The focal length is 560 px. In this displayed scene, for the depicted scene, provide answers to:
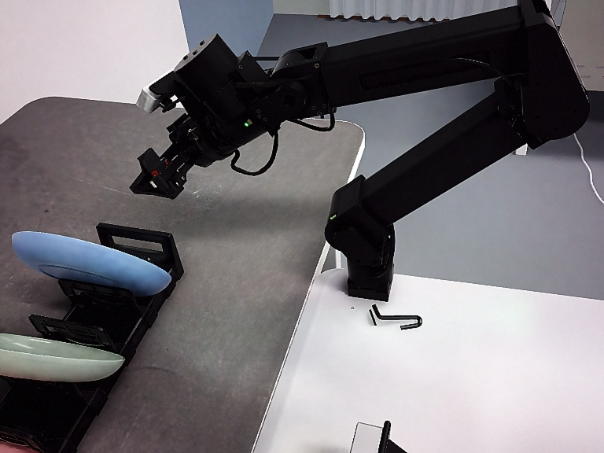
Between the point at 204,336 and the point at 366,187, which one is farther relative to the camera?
the point at 204,336

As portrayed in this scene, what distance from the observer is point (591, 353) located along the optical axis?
2.148ft

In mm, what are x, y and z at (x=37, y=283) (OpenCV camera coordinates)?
(-392, 84, 823)

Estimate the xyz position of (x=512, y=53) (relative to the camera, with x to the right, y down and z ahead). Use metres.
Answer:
(0.189, -0.156, 0.498)

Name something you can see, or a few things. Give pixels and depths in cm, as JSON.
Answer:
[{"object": "green plate", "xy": [25, 353], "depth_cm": 52.5}, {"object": "blue plate", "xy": [57, 262], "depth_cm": 62.5}]

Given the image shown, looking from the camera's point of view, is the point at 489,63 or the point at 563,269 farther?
the point at 563,269

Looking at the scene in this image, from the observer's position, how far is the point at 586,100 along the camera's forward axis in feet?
1.634

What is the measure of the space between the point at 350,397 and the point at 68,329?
34.5 centimetres

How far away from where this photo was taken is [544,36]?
468 mm

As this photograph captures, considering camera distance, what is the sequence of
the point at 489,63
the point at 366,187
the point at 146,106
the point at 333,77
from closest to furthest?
the point at 489,63
the point at 333,77
the point at 146,106
the point at 366,187

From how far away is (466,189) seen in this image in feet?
6.973

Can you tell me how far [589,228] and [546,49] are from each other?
5.403 feet

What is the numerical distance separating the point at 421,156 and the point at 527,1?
0.178 metres

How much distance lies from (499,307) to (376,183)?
24.1 cm

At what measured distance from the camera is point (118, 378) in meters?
0.685

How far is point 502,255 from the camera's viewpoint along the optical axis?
1848 millimetres

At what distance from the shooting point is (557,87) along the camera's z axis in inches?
19.49

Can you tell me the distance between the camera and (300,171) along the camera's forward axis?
38.96 inches
